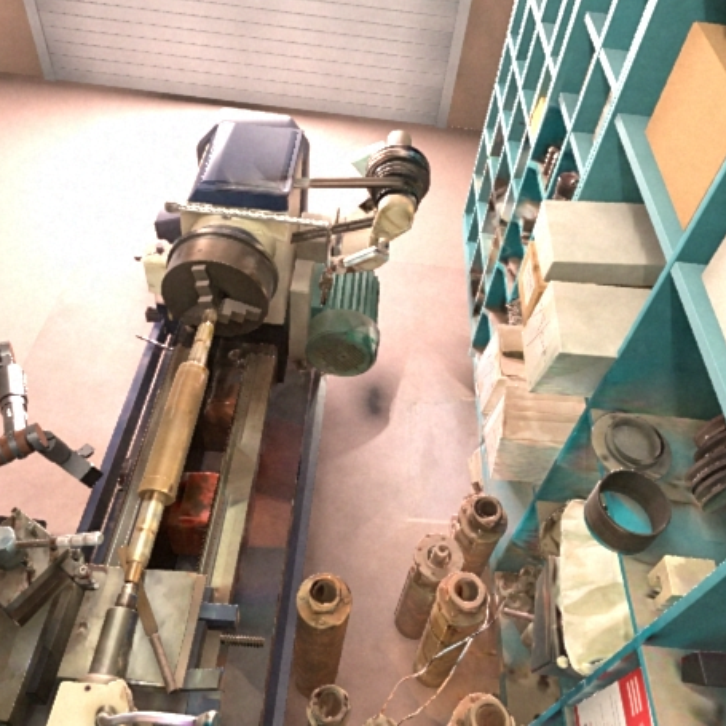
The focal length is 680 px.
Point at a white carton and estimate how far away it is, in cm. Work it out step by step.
Position in the image: (573, 355)
Edges: (544, 393), (600, 285)
Span in pixels = sqrt((600 - 544)^2 + (393 - 285)^2) = 122 px
Physical span ≈ 24.4 cm
Distance = focal length * physical span / span in pixels = 680 * 24.4 / 122 = 136.0 cm
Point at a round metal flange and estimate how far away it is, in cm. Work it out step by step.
Position in the image: (639, 452)
Edges: (590, 436), (671, 453)
Span in pixels = sqrt((671 - 590)^2 + (453 - 436)^2) = 83 px
Physical span ≈ 15.6 cm
Distance = focal length * physical span / span in pixels = 680 * 15.6 / 83 = 127.8 cm
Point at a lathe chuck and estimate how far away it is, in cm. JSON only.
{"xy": [238, 257], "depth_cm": 153.0}
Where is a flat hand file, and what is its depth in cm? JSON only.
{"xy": [149, 618], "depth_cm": 124.4}
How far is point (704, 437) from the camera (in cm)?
128.0
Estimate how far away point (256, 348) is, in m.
2.01
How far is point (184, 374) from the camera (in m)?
1.40
